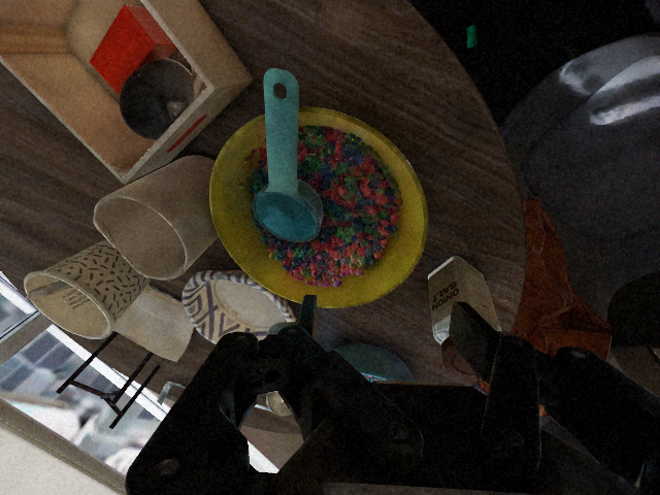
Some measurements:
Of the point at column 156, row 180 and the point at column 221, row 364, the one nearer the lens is the point at column 221, row 364.
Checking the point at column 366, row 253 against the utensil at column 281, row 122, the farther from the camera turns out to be the point at column 366, row 253.
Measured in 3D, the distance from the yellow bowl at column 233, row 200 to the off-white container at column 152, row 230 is 0.093 m.
